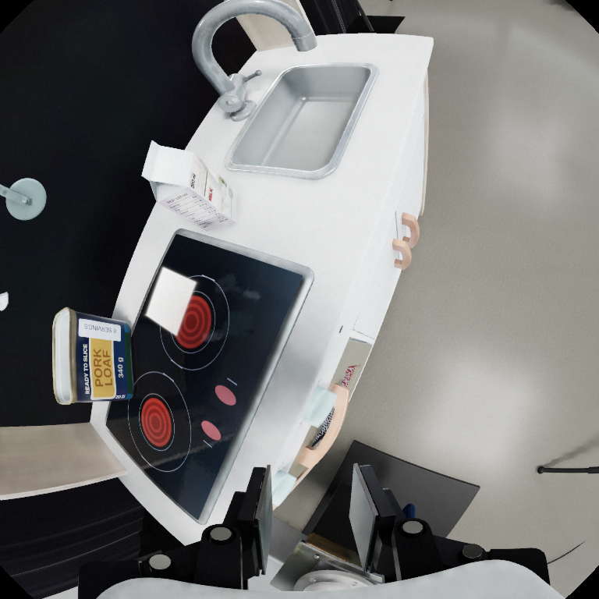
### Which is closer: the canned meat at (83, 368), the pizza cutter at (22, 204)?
pizza cutter

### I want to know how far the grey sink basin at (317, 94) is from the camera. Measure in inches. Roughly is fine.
12

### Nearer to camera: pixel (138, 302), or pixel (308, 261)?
pixel (308, 261)

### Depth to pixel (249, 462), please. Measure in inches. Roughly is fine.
8

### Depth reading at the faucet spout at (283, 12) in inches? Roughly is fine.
6

